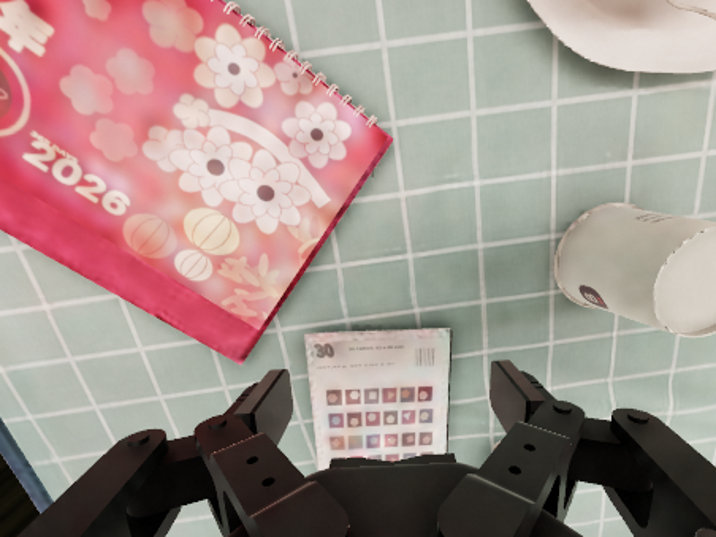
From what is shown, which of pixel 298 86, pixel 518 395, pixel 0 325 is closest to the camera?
pixel 518 395

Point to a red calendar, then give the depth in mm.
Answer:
(0, 60), 208 mm

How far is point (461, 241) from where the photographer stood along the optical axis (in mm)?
218

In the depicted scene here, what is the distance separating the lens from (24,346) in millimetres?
254

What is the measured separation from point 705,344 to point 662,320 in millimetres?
134

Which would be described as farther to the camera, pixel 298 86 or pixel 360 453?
pixel 360 453

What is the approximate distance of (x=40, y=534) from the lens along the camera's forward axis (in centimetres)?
6.5

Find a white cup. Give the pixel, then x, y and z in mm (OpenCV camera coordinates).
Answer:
(662, 289), at (149, 10, 145)

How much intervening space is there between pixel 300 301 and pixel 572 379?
0.211m

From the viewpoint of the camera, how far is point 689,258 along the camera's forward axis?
0.142m

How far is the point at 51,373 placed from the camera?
0.257 meters

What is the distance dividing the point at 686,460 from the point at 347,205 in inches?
7.34

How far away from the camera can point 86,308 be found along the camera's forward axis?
245mm

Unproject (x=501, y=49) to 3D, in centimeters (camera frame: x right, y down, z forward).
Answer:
(8.3, -12.0, 19.7)

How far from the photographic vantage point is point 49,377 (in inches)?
10.14

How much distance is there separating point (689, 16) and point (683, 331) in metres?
0.172

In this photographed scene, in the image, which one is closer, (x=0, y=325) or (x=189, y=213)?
(x=189, y=213)

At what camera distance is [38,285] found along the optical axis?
244 millimetres

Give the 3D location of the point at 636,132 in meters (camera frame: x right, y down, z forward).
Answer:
(0.172, -0.082, 0.198)
